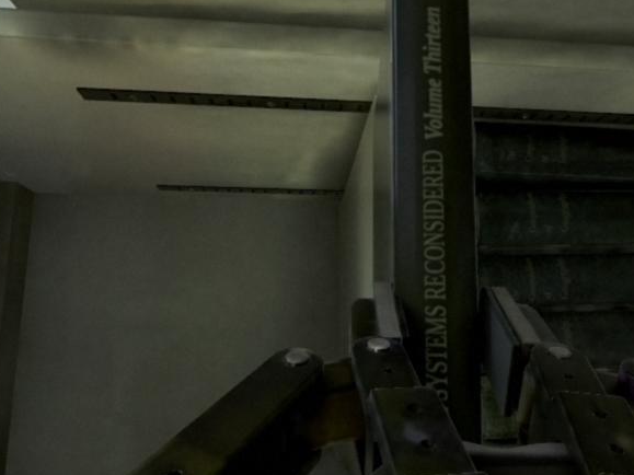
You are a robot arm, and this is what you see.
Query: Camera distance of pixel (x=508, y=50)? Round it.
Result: Approximately 14 inches.
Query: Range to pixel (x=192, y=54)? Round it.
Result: Approximately 14 inches.
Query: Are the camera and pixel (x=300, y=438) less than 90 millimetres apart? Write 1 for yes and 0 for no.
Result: 0
